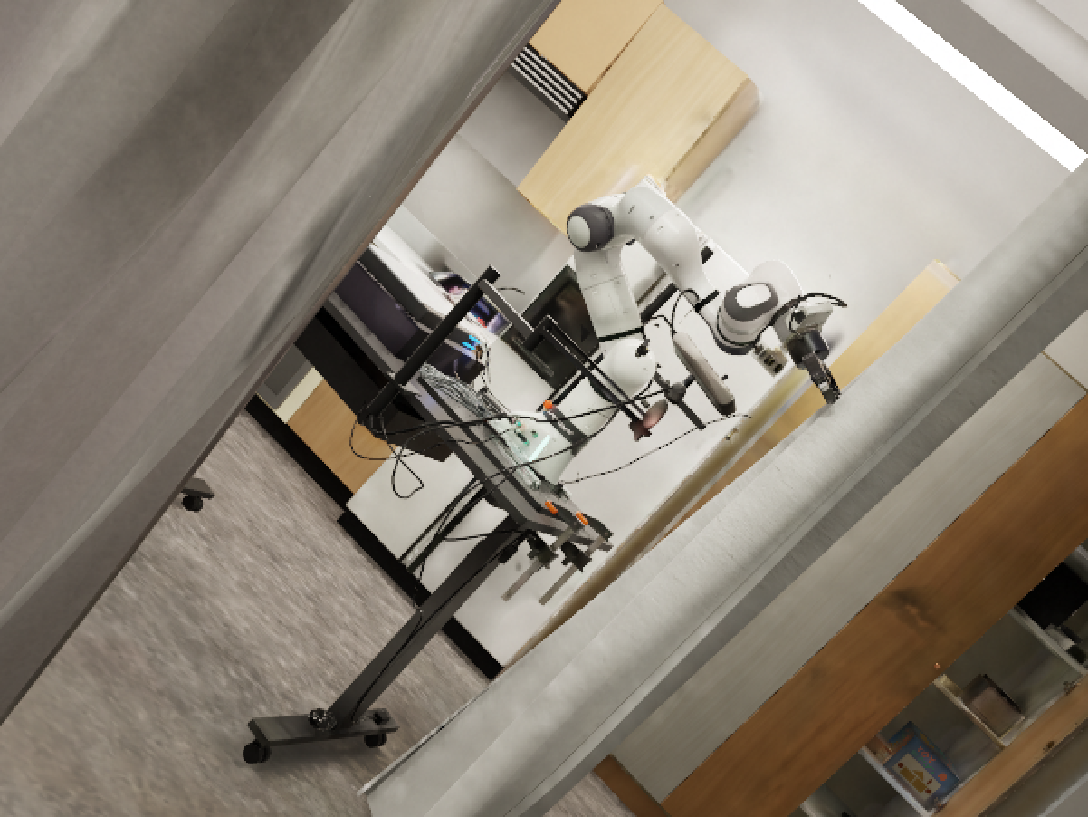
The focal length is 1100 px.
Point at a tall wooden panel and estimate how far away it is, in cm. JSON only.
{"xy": [971, 584], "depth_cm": 368.7}
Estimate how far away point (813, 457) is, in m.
2.155
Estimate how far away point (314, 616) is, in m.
3.371
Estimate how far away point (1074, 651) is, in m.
3.653
